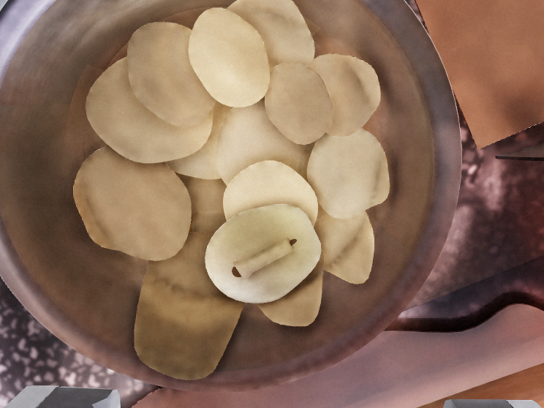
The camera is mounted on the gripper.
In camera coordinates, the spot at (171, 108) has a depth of 322mm.
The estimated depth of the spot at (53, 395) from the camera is 81mm.
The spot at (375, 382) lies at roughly 588mm from the camera.
